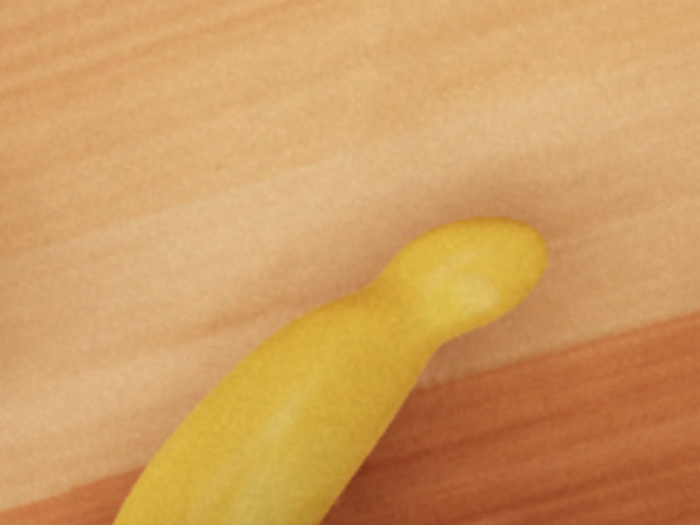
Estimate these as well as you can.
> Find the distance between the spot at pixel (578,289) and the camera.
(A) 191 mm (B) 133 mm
(A) 191 mm
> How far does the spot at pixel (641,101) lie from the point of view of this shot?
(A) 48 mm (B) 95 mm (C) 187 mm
(C) 187 mm
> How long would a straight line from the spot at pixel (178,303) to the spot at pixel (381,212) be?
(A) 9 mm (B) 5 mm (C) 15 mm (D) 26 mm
(D) 26 mm
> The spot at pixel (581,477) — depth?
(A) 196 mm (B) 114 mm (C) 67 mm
(A) 196 mm
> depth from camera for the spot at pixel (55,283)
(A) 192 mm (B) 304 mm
(A) 192 mm
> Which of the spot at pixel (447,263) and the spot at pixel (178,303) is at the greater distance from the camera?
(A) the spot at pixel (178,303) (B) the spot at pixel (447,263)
(A) the spot at pixel (178,303)
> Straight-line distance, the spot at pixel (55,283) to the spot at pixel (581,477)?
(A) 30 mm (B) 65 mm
(B) 65 mm
